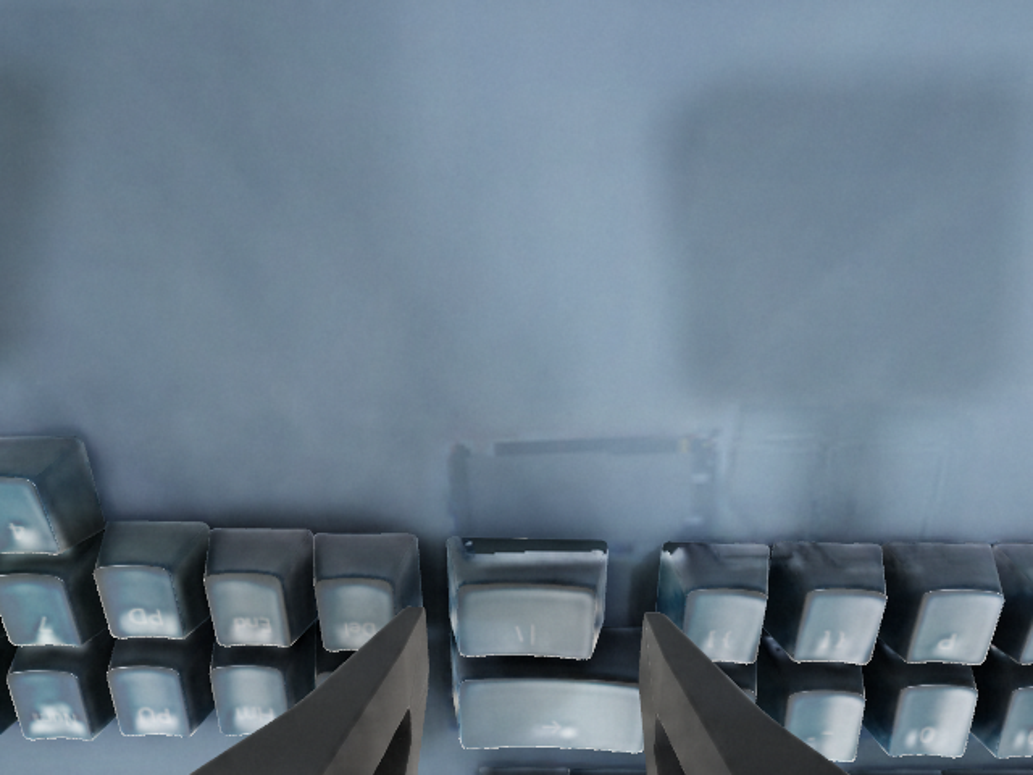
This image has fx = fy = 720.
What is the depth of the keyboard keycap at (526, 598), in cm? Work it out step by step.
Actual span ≈ 2.7 cm
Endpoints: (448, 596), (605, 600)
Apparent span = √((605 - 448)² + (600 - 596)²) = 157 px
Depth = focal length · actual span / apparent span = 720 · 2.7 / 157 = 12.4 cm
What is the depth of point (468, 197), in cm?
10.2
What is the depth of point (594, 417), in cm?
11.4
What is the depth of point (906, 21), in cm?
9.2
